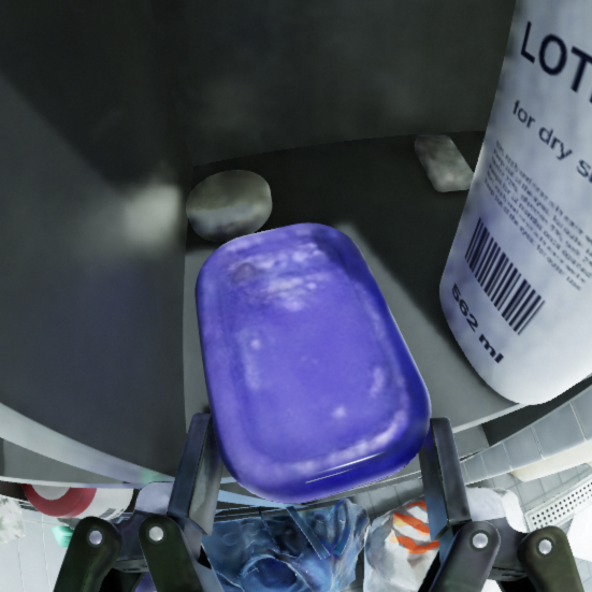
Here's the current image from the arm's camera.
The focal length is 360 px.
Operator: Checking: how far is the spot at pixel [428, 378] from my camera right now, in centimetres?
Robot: Somewhere near 13.9 cm.
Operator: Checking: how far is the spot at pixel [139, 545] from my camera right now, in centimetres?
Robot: Approximately 7.9 cm.
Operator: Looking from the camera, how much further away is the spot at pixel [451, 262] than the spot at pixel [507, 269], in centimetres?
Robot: I'd say 4.0 cm.
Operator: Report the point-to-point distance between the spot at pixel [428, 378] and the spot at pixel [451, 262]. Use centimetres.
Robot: Roughly 4.8 cm in a straight line.
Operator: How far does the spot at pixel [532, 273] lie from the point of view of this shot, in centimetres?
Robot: 8.4 cm.
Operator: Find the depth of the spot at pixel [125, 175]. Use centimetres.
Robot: The depth is 11.7 cm.
